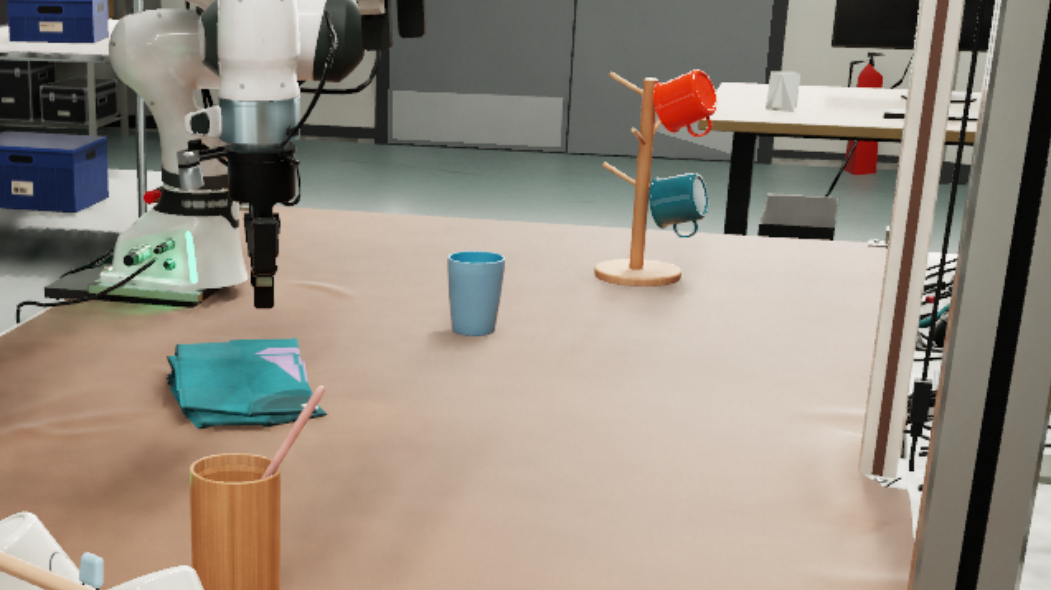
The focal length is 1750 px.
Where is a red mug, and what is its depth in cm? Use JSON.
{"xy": [682, 94], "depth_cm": 258.2}
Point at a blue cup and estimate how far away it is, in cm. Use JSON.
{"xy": [472, 299], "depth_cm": 239.9}
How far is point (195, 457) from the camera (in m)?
1.95
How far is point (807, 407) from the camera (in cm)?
212.3
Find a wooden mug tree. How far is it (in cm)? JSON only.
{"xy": [657, 271], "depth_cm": 272.8}
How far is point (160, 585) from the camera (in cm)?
120.1
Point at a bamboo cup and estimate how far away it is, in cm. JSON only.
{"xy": [230, 505], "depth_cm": 150.9}
